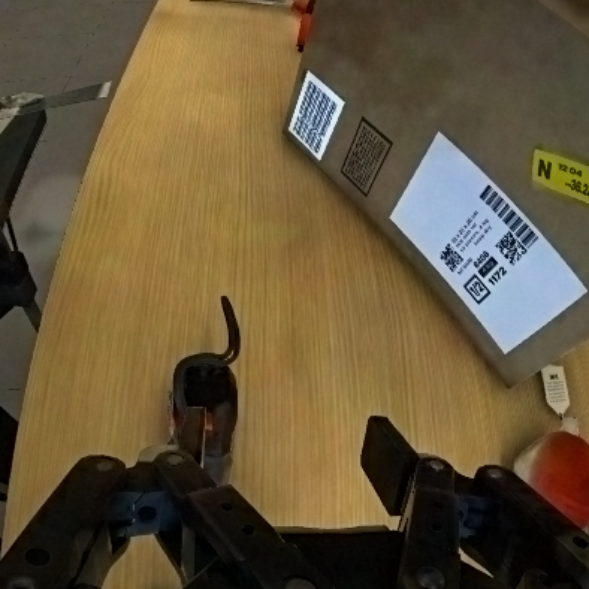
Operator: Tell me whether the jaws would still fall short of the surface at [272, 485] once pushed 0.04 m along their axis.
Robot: Yep
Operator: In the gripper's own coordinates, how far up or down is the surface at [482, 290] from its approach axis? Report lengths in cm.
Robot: Up: 3.6 cm.
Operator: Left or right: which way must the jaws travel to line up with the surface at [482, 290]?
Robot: right
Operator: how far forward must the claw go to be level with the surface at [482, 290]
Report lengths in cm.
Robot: 15.2 cm.
